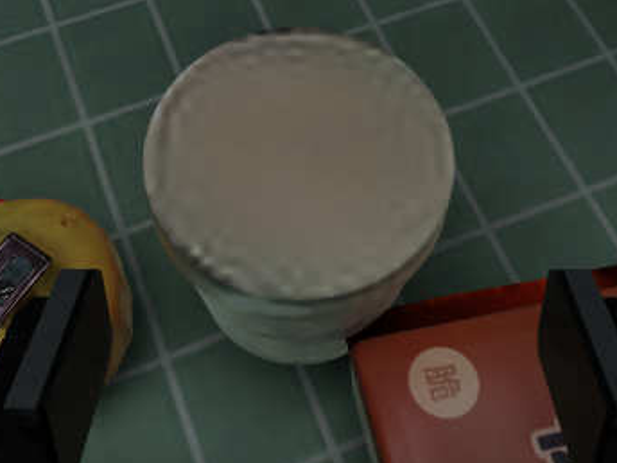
For this image, is the surface at (330, 115) less than 0.1 metres away from the camera? -> No
For this image, is the surface at (17, 277) less than 0.4 metres away from the camera? -> Yes
For this image, is the surface at (255, 230) less than 0.084 metres away from the camera? -> No
For this image, is the surface at (411, 227) less than 0.4 metres away from the camera? -> Yes
For this image, is the surface at (424, 106) less than 0.1 metres away from the camera? -> No
For this image, is the surface at (375, 115) less than 0.3 metres away from the camera? -> Yes
I want to know how far the surface at (269, 31) is from the camera. Measure in m. -> 0.224
how far the surface at (424, 106) from the surface at (411, 227)
Measure in m. -> 0.034
